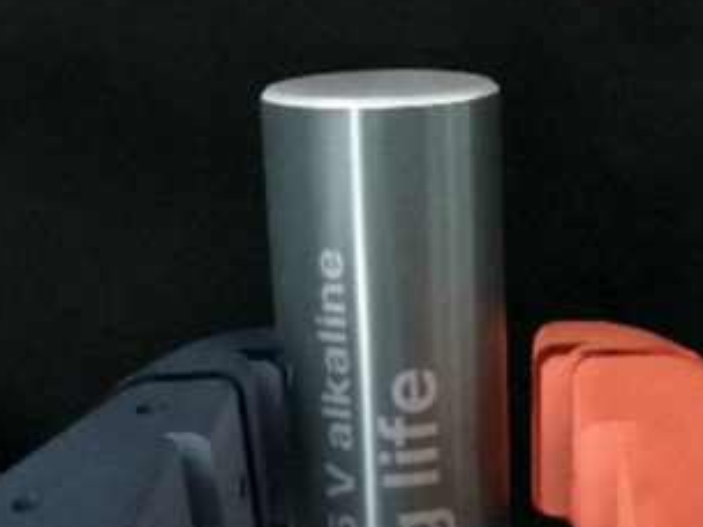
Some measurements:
From the viewpoint of this photo, the grey battery at x=419, y=336 is seventy-eight millimetres away.
From the viewpoint of this photo, the surface at x=572, y=232 is one hundred twenty-five millimetres away.
From the viewpoint of this photo, the surface at x=542, y=479 is eighty-four millimetres away.
From the viewpoint of this photo, the surface at x=697, y=468 is sixty-six millimetres away.
From the viewpoint of this photo, the surface at x=477, y=484 is eighty-two millimetres away.
